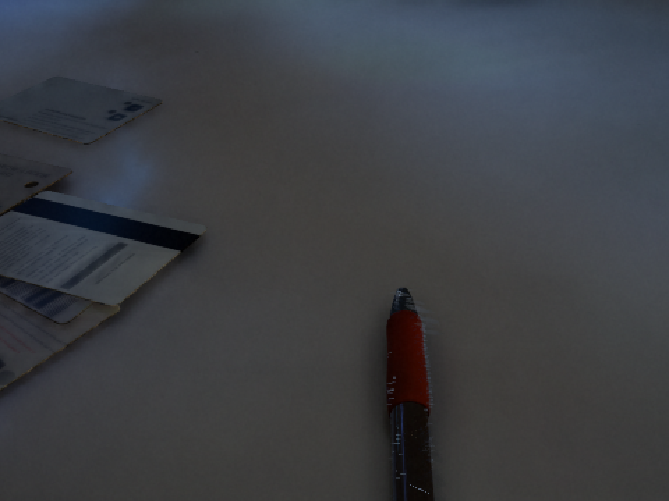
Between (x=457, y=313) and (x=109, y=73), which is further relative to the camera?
(x=109, y=73)

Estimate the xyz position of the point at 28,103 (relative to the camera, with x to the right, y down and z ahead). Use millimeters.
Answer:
(-166, -80, 405)

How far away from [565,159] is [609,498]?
0.177 metres

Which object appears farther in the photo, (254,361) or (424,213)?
(424,213)

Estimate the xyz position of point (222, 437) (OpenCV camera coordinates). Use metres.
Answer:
(-0.031, 0.053, 0.208)

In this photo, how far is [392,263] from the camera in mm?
270

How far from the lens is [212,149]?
1.155ft

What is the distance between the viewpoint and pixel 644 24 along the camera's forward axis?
0.454 meters

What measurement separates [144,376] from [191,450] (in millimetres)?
35

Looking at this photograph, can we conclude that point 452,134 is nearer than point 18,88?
Yes

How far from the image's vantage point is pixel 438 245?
0.277 meters

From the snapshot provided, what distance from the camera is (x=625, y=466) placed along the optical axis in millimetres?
191

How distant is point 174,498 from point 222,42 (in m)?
0.343

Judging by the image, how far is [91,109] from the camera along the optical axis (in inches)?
15.51

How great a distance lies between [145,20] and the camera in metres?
0.518

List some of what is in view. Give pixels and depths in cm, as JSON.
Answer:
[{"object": "flat striped rectangle", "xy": [78, 252], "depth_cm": 27.8}, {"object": "small flat rectangle", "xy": [78, 103], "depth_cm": 40.1}, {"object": "pen", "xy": [409, 450], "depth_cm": 18.7}]

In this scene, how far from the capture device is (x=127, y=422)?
21.5 centimetres

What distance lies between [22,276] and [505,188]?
0.190 m
